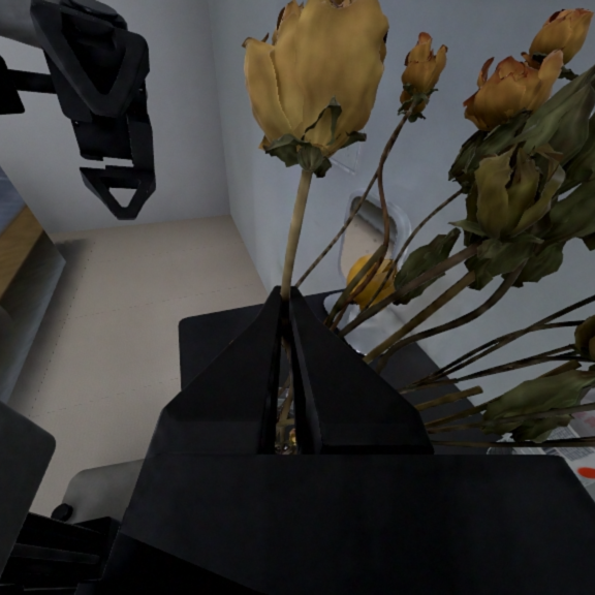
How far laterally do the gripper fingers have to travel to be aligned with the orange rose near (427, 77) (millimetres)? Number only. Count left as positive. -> -54
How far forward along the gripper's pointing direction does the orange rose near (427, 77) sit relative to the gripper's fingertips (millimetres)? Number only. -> 42
